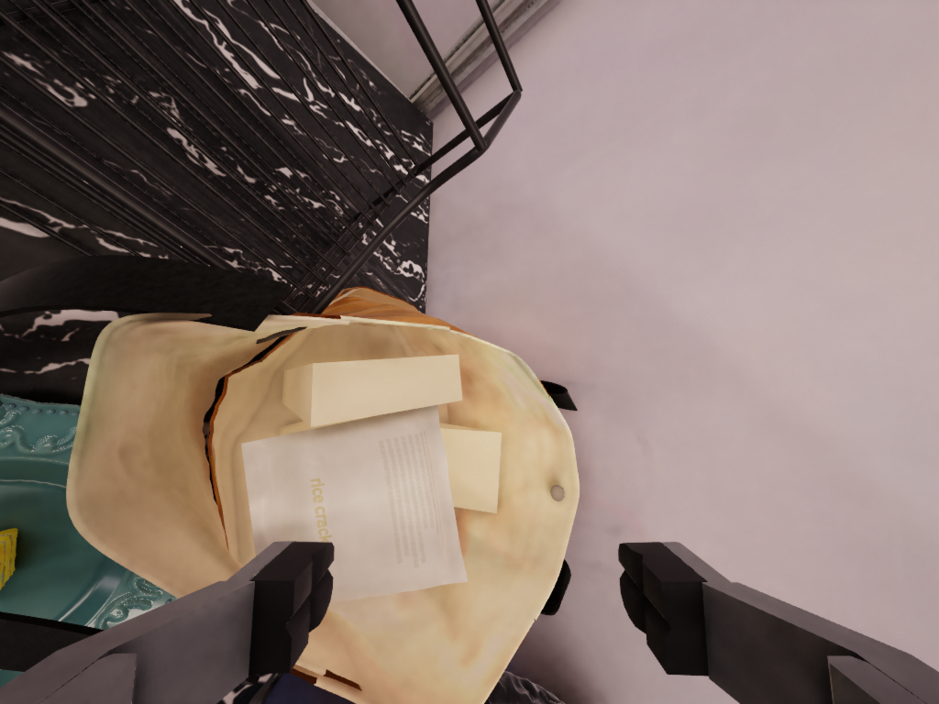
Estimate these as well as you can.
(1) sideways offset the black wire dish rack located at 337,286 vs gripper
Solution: left by 77 millimeters
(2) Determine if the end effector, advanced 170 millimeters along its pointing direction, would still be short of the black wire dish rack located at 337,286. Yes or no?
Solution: no
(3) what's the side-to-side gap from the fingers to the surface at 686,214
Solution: right by 186 millimeters
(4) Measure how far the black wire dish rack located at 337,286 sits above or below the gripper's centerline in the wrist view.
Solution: up by 103 millimeters
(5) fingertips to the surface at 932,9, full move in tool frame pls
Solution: right by 279 millimeters, then up by 275 millimeters, then forward by 68 millimeters
